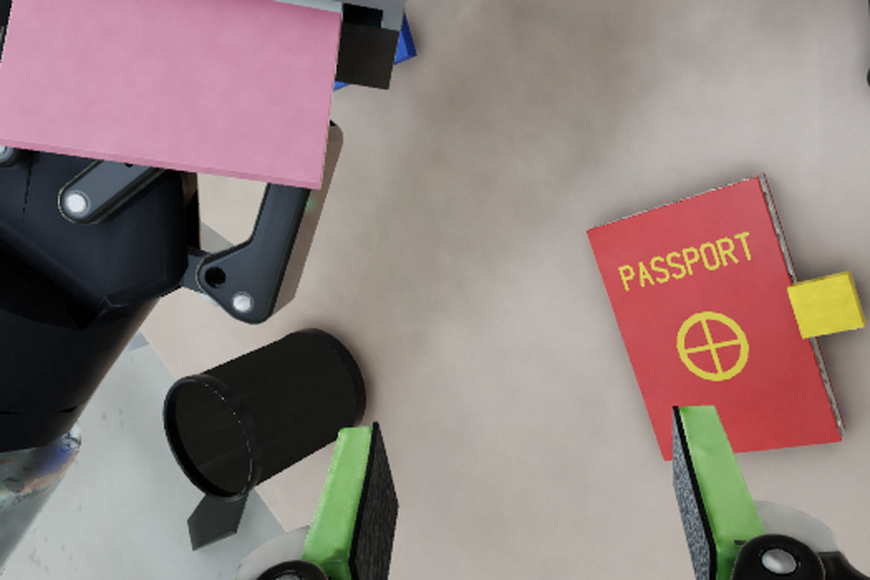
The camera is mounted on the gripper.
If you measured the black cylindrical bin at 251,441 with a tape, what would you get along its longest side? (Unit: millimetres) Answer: 125
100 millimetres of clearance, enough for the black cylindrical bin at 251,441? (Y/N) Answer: Y.
